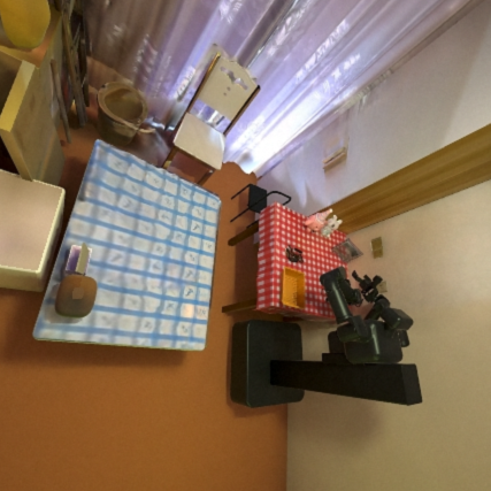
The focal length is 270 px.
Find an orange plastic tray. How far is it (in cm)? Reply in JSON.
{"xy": [297, 278], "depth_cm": 190.2}
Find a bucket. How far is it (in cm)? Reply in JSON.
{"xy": [116, 130], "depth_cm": 198.3}
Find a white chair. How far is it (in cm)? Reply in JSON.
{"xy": [229, 96], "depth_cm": 199.2}
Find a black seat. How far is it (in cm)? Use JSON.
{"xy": [254, 198], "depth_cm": 243.4}
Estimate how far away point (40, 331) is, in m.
1.21
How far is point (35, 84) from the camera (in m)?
1.14
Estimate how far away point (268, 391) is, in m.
2.01
